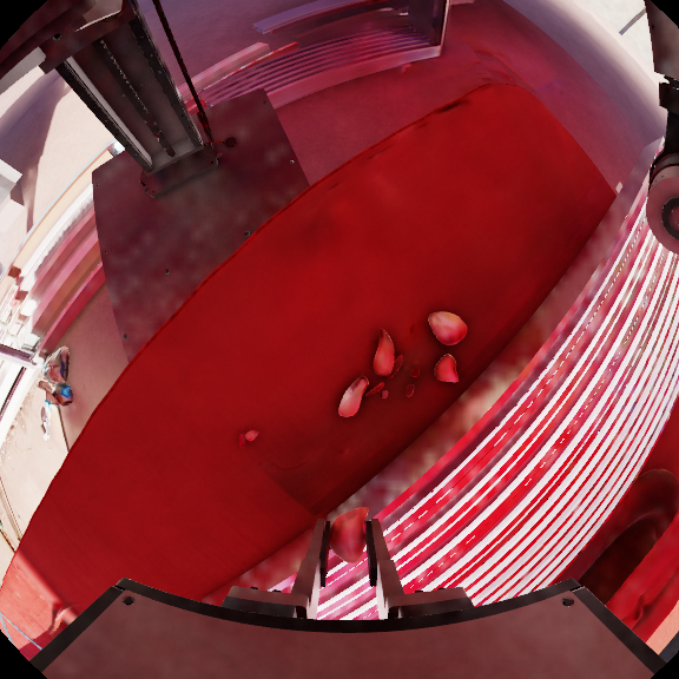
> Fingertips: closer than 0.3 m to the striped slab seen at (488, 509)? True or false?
True
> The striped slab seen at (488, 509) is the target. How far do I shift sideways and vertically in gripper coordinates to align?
0.112 m right, 0.026 m down
